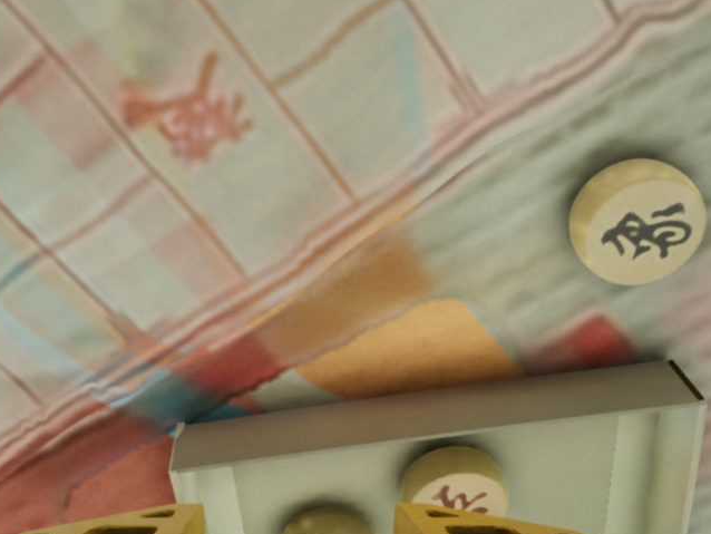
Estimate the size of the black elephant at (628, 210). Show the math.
Actual span ~ 2.7 cm
Opposite edges: (599, 171), (674, 270)
Apparent span = sqrt((674 - 599)**2 + (270 - 171)**2) = 124 px
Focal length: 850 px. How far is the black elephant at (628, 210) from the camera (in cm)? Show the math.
Distance = focal length * actual span / apparent span = 850 * 2.7 / 124 = 18.5 cm
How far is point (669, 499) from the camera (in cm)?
21.2
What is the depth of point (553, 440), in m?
0.214
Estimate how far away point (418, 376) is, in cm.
20.4
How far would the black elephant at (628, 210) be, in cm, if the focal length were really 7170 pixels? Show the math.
Distance = focal length * actual span / apparent span = 7170 * 2.7 / 124 = 156.1 cm
